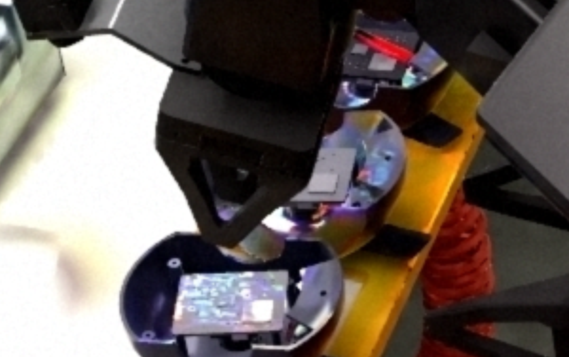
Is pixel x=277, y=143 nearer to the camera than pixel x=537, y=65, or the other way round?

pixel x=537, y=65

Work out how far the circuit board at x=230, y=318 is from the camera's viewpoint. (in centimeters) Number only.

107.6

What depth would a depth sensor at the camera report for pixel x=365, y=114 in centimeters? Number only.

117.0

